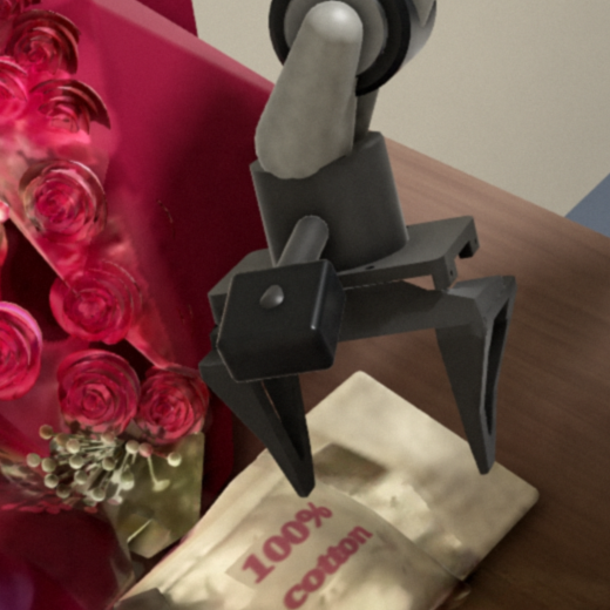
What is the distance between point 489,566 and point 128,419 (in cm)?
21.8

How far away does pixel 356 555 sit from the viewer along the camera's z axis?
1.18 metres

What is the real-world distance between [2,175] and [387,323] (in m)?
0.36

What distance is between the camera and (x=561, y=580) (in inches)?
48.58

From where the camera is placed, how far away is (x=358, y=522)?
118.9 centimetres

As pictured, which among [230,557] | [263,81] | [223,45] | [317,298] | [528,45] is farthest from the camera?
[528,45]

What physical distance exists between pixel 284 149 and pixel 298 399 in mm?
134

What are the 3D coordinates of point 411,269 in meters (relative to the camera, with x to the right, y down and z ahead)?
(0.042, -0.014, 1.011)

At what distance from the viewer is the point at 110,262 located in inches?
52.15

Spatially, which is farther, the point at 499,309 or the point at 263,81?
the point at 263,81

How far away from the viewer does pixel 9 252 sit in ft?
4.76

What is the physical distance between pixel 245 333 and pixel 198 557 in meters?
0.24

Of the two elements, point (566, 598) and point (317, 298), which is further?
point (566, 598)

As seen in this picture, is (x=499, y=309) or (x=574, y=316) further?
(x=574, y=316)

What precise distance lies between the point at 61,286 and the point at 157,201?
0.07 m

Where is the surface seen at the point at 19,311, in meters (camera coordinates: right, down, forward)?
(-0.147, 0.003, 1.306)

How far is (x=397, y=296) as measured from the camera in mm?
1019

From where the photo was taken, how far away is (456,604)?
124.8cm

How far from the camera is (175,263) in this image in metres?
1.34

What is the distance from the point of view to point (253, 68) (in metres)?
2.32

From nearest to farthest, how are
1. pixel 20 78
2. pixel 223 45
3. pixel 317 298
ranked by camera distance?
pixel 317 298, pixel 20 78, pixel 223 45

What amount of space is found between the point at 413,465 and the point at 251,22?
3.735 feet

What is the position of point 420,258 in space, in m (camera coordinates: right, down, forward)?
(0.046, -0.018, 1.015)
